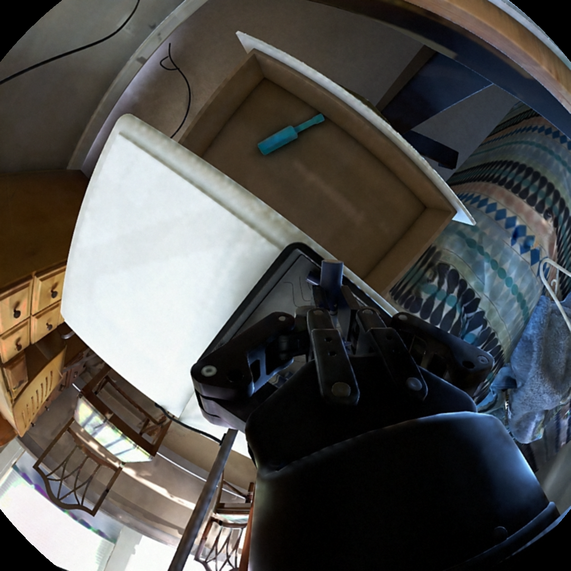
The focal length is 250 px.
pixel x=346, y=337 distance to camera = 142 mm.
camera range to the chair at x=98, y=418 = 830 mm.
lens-to-white clothes hanger at x=554, y=296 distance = 243 mm.
